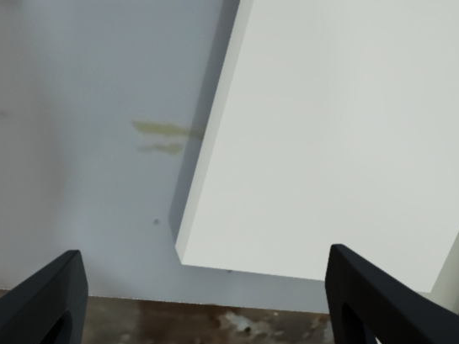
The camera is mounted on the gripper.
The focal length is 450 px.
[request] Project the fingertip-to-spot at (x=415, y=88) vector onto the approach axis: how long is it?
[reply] 9.6 cm
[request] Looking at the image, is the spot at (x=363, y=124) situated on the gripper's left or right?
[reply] right
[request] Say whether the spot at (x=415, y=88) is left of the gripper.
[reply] no
